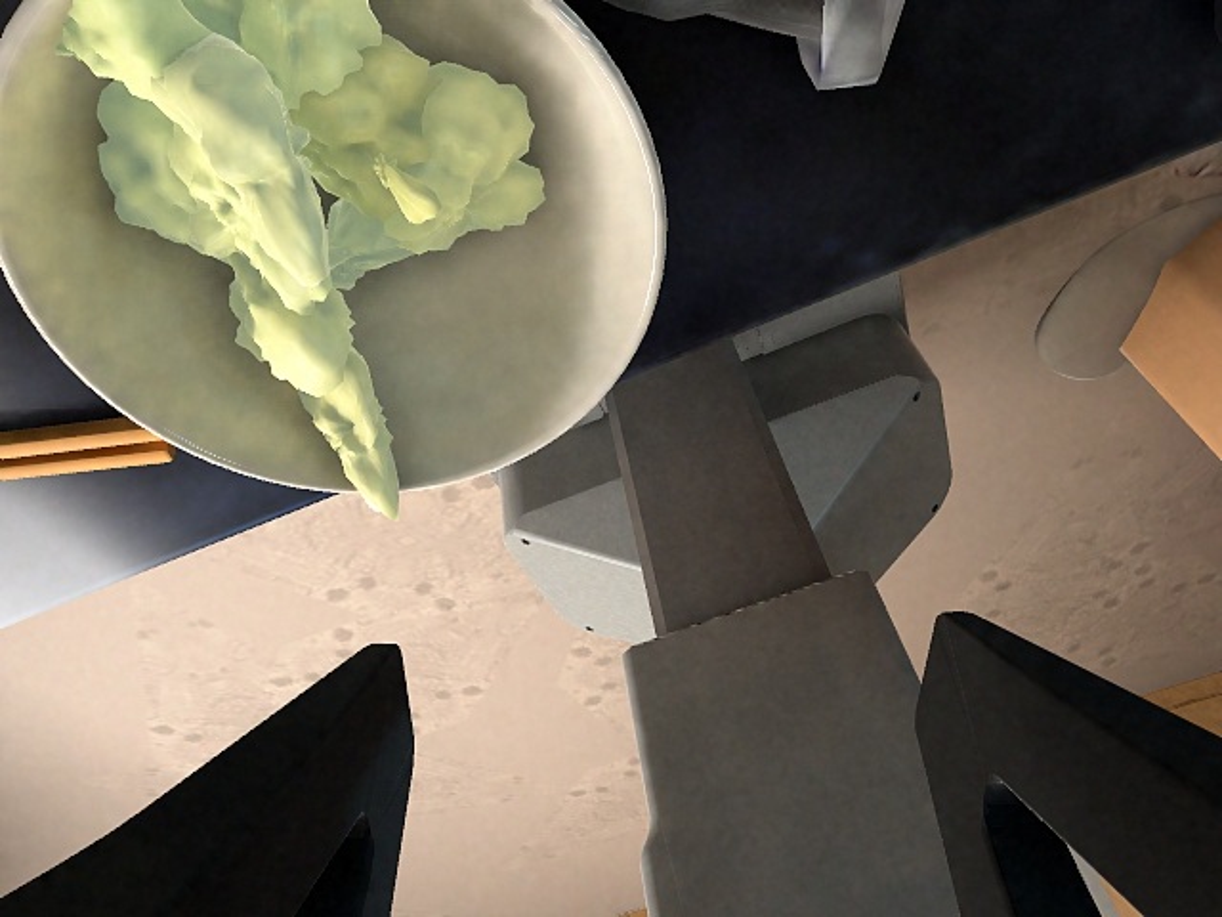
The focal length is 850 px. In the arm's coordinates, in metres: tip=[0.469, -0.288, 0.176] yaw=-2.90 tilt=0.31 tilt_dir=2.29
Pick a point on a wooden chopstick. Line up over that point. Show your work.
Wooden chopstick: pixel (21, 470)
Going straight down, the gripper lands at: (536, 91)
Offset right in the image ≈ -0.162 m
Offset up in the image ≈ -0.109 m
Image right, in the arm's axes = (cos(yaw), sin(yaw)) = (cos(-2.90), sin(-2.90)) = (-0.971, -0.239)
Image up, in the arm's axes = (-sin(yaw), cos(yaw)) = (0.239, -0.971)
Move = offset right × image right + offset up × image up = -0.162 × (-0.971, -0.239) + (-0.109) × (0.239, -0.971) = (0.131, 0.145) m
Target = tip + move = (0.469, -0.288) + (0.131, 0.145) = (0.600, -0.143) m
Distance to move = √(0.131² + 0.145²) = 0.195 m
Lined up to begin with (within 0.02 m)? 0.195 ≥ 0.02, so no
